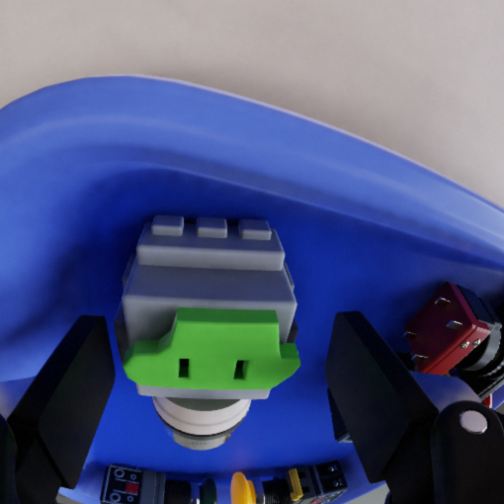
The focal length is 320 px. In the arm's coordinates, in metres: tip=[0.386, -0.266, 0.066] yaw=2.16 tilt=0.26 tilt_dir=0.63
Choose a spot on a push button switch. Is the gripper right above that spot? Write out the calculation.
Push button switch: at (180, 498)
Spot straight below the gripper: (219, 318)
Error right in the picture ≈ -0.024 m
Error up in the picture ≈ -0.171 m
Picture right, in the arm's axes = (cos(yaw), sin(yaw)) = (cos(2.16), sin(2.16)) = (-0.556, 0.831)
Picture up, in the arm's axes = (-sin(yaw), cos(yaw)) = (-0.831, -0.556)
Move = error right * picture right + error up * picture up = -0.024 * (-0.556, 0.831) + (-0.171) * (-0.831, -0.556) = (0.155, 0.075) m
Goal = tip + move = (0.386, -0.266) + (0.155, 0.075) = (0.541, -0.191) m
Length of the move = sqrt(0.155^2 + 0.075^2) = 0.172 m
Lined up (within 0.02 m)? 0.172 >= 0.02, so no
